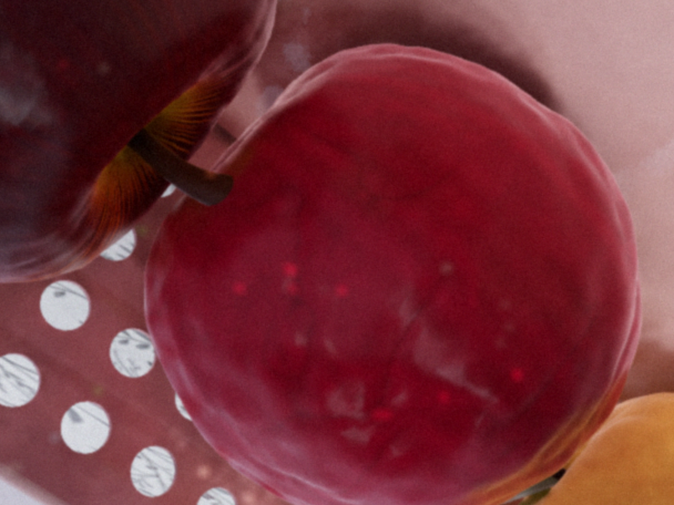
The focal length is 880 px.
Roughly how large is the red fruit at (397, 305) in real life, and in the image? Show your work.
Physical span ≈ 6.7 cm
Edge pixels: (237, 470), (573, 124)
Span in pixels = √((573 - 237)² + (470 - 124)²) = 482 px
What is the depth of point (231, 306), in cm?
11.1
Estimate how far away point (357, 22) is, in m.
0.144
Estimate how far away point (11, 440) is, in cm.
14.8
